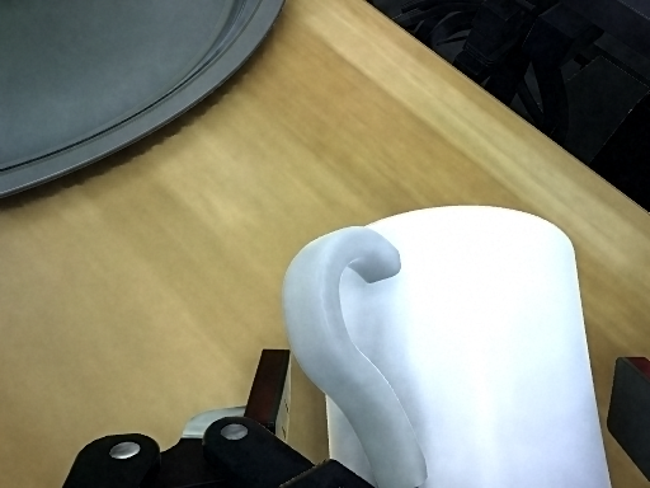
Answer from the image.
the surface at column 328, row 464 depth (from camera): 0.095 metres
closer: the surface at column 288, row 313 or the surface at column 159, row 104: the surface at column 288, row 313
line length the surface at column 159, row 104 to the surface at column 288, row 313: 0.146 metres
